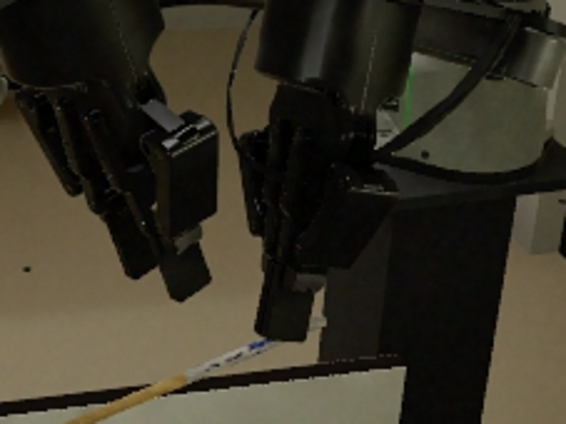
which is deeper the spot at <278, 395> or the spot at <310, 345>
The spot at <310, 345>
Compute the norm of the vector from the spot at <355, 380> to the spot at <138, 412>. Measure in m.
~0.18 m
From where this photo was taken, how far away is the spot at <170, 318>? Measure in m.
~2.68 m
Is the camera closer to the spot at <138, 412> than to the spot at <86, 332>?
Yes
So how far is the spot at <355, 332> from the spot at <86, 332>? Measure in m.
~1.20 m
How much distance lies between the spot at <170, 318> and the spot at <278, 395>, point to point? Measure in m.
~1.53 m
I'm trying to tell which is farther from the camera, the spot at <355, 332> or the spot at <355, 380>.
The spot at <355, 332>
